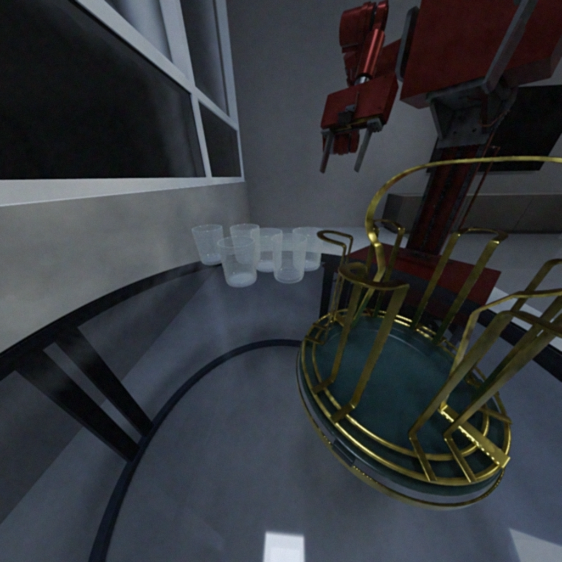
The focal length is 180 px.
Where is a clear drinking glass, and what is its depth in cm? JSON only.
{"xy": [294, 265], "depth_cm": 38.9}
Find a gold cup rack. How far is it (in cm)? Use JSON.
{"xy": [411, 405], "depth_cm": 18.2}
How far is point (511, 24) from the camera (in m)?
0.201
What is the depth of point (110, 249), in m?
0.622
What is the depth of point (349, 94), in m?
0.441
